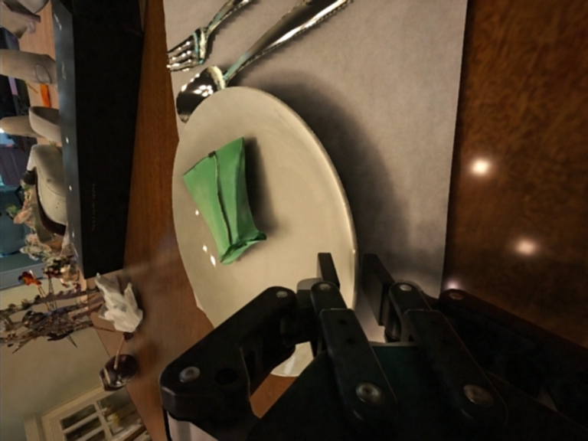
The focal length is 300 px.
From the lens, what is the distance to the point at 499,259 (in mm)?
140

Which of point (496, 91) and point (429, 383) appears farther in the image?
point (496, 91)

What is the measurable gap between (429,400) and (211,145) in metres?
0.25

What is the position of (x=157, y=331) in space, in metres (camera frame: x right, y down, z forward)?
(-0.237, 0.194, 0.519)

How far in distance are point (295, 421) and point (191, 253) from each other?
10.45 inches

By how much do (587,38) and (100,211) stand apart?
551mm

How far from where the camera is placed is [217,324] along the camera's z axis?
28.8cm

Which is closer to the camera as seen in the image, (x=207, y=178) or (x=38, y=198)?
(x=207, y=178)

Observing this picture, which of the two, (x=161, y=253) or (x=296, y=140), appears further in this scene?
(x=161, y=253)

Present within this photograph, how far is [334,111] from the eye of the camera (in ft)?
0.60

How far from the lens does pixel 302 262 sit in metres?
0.22

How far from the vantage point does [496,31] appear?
12.5 centimetres

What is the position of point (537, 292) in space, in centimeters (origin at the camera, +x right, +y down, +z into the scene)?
(10.8, 3.2, 13.2)

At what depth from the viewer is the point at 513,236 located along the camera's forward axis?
134 millimetres

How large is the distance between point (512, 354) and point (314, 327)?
6.9 centimetres

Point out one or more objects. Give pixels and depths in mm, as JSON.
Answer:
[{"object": "long black box", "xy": [107, 119], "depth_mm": 383}, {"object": "openwork ornament", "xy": [34, 318], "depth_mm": 540}, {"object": "silver spoon", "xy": [192, 89], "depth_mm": 268}, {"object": "silver fork", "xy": [197, 37], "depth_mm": 265}, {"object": "green packet", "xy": [232, 215], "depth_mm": 223}]

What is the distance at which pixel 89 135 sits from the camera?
38.2 centimetres

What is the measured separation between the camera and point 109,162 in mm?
424
